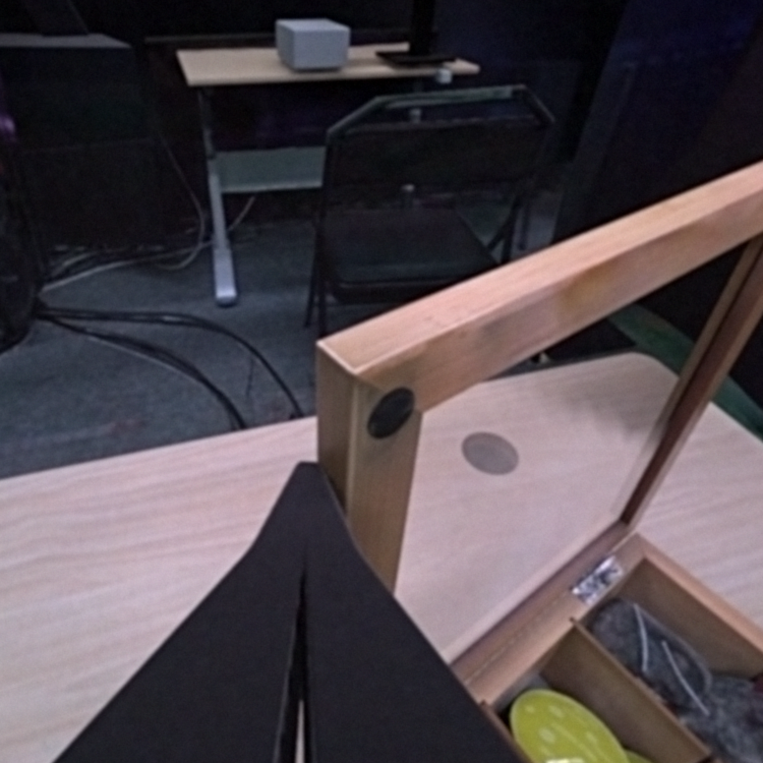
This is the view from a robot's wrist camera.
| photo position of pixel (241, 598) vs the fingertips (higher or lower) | lower |
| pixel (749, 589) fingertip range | 42.9 centimeters |
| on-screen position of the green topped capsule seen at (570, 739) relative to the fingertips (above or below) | below |
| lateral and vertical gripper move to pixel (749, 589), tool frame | 30.8 centimeters right, 25.3 centimeters down |
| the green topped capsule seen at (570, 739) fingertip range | 23.4 centimeters |
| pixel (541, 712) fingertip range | 23.5 centimeters |
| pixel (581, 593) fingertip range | 25.7 centimeters |
